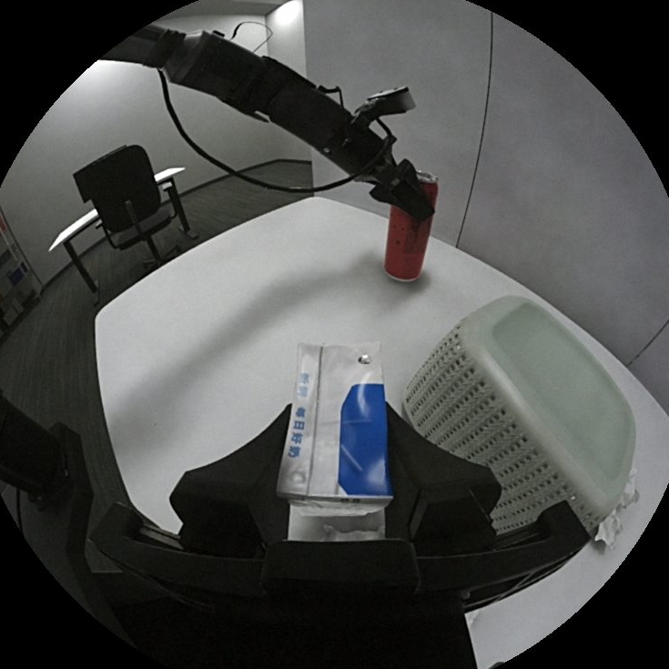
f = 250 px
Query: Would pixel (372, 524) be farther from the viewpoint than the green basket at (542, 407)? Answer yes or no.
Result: Yes
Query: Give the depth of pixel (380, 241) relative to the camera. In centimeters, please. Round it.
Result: About 42 cm
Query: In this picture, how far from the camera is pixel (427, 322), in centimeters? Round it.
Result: About 29 cm
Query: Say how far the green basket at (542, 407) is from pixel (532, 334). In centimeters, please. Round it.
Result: About 6 cm
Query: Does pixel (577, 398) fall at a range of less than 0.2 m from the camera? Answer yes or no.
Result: Yes
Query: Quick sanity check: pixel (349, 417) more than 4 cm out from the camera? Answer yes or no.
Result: Yes
